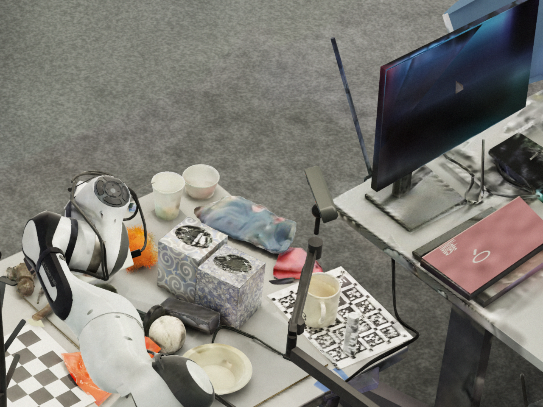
Query: How far back from point (122, 345) is the red notebook at (512, 235) along the optical axis? Use cm.
Result: 144
Query: Does the blue cloth at (230, 220) sit beyond the 220 cm mark from the camera? Return a boolean.
Result: True
Query: Tell me if point (467, 206) is beyond 1000 cm from the camera. Return a boolean.
Result: False
Query: How distant is the monitor at (463, 68) from the floral tissue box at (233, 288)? Use cm.
Result: 77
Query: Camera-to-floral tissue box at (233, 288) range? Use cm.
Result: 444
